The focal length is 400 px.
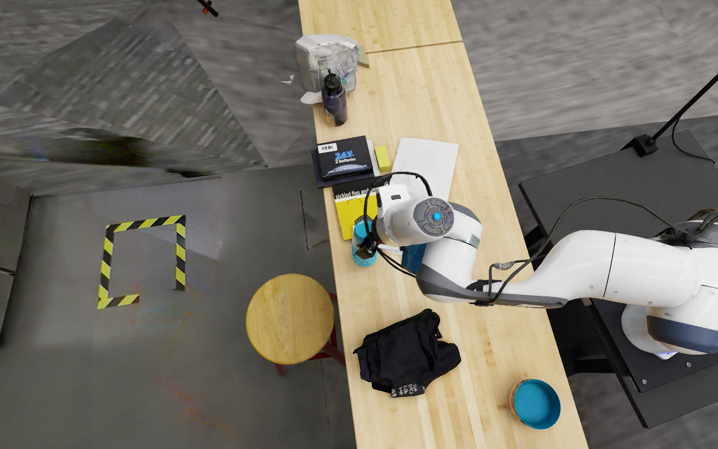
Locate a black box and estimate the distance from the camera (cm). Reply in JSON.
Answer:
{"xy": [331, 165], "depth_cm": 126.5}

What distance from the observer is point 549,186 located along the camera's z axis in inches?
53.41

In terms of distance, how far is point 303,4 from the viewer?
1576 mm

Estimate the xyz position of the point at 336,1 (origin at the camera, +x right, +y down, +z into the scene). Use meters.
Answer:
(-0.088, -0.885, 1.580)

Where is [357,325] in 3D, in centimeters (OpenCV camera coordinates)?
(-0.6, 29.2, 114.8)

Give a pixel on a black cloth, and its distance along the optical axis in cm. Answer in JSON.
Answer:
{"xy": [414, 343], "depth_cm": 101.8}

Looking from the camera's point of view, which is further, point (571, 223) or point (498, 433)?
point (571, 223)

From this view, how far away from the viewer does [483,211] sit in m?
1.267

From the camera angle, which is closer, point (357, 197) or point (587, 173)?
point (357, 197)

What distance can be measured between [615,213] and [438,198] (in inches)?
37.36

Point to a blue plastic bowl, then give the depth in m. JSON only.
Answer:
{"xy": [532, 402], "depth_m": 1.055}

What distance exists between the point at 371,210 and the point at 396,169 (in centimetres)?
16.8

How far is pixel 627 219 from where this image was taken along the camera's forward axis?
131.4cm

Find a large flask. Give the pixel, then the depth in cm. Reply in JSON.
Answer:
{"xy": [340, 116], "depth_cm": 132.3}

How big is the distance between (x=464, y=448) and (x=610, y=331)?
535mm

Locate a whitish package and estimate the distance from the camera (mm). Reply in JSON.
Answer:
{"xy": [341, 49], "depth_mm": 1191}

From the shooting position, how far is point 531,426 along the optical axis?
1005 mm

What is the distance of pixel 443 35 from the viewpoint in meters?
1.516

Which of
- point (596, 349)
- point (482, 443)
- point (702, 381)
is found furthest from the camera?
point (596, 349)

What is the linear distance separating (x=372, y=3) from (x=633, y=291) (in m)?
1.425

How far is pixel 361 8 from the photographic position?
1.565 m

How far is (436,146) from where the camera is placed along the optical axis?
4.345 feet
